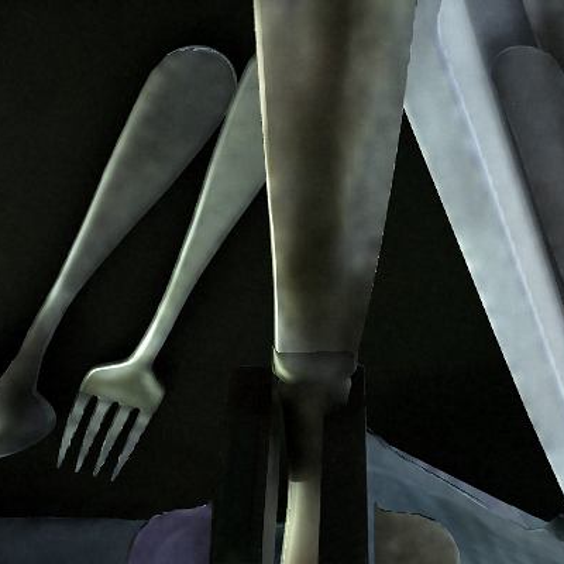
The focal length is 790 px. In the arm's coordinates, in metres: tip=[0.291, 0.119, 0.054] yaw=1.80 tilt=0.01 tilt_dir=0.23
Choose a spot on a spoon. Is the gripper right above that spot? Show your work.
Spoon: at (9, 418)
Spot straight below the gripper: (308, 165)
Gap right in the picture ≈ -0.087 m
Gap up in the picture ≈ -0.075 m
Picture right, in the arm's axes = (cos(yaw), sin(yaw)) = (cos(1.80), sin(1.80)) = (-0.227, 0.974)
Picture up, in the arm's axes = (-sin(yaw), cos(yaw)) = (-0.974, -0.227)
Move = gap right * picture right + gap up * picture up = -0.087 * (-0.227, 0.974) + (-0.075) * (-0.974, -0.227) = (0.093, -0.068) m
New position = tip + move = (0.291, 0.119) + (0.093, -0.068) = (0.384, 0.051) m
Distance to move = sqrt(0.093^2 + (-0.068)^2) = 0.115 m
Lined up (within 0.02 m)? 0.115 >= 0.02, so no
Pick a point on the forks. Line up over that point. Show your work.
Forks: at (219, 195)
Spot straight below the gripper: (308, 165)
Gap right in the picture ≈ -0.022 m
Gap up in the picture ≈ -0.004 m
Picture right, in the arm's axes = (cos(yaw), sin(yaw)) = (cos(1.80), sin(1.80)) = (-0.227, 0.974)
Picture up, in the arm's axes = (-sin(yaw), cos(yaw)) = (-0.974, -0.227)
Move = gap right * picture right + gap up * picture up = -0.022 * (-0.227, 0.974) + (-0.004) * (-0.974, -0.227) = (0.009, -0.021) m
New position = tip + move = (0.291, 0.119) + (0.009, -0.021) = (0.300, 0.098) m
Distance to move = sqrt(0.009^2 + (-0.021)^2) = 0.023 m
Already lined up (within 0.02 m)? 0.023 >= 0.02, so no
